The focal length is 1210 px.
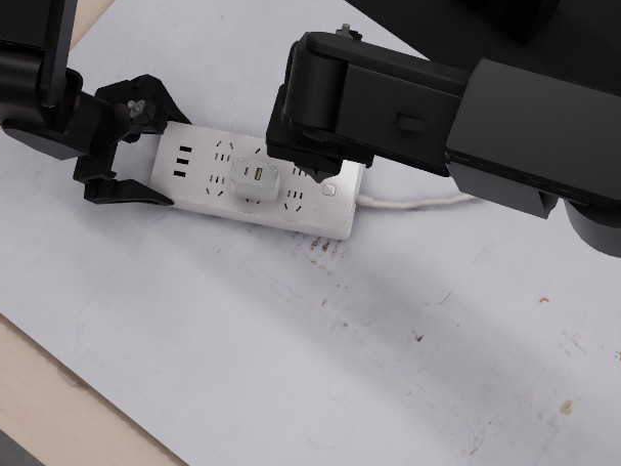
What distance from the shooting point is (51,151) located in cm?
120.1

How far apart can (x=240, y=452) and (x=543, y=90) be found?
524 mm

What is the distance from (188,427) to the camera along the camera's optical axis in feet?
4.031

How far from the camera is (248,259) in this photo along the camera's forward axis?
4.181 feet

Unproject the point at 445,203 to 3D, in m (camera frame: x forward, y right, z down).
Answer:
(1.279, 0.142, -0.031)

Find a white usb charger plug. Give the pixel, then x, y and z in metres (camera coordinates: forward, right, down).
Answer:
(263, 184), at (1.216, -0.047, -0.048)

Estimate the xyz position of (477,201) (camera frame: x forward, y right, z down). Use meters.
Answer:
(1.288, 0.177, -0.034)

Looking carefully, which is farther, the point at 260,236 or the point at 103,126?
the point at 260,236

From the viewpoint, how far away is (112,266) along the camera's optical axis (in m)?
1.274

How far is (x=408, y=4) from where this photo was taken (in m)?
1.861

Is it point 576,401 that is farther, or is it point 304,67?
point 576,401

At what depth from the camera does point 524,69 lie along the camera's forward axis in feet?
2.940

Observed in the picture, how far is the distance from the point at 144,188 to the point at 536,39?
838 millimetres

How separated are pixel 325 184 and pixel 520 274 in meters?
0.223

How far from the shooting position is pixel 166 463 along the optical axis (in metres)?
1.237

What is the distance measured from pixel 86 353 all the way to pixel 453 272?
39.0 centimetres

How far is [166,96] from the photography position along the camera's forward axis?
125.0 cm

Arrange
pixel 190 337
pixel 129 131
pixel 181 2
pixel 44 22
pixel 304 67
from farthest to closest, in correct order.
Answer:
pixel 181 2
pixel 190 337
pixel 129 131
pixel 44 22
pixel 304 67

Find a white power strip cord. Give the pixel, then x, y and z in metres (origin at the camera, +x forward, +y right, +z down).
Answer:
[419, 202], at (1.279, 0.115, -0.032)
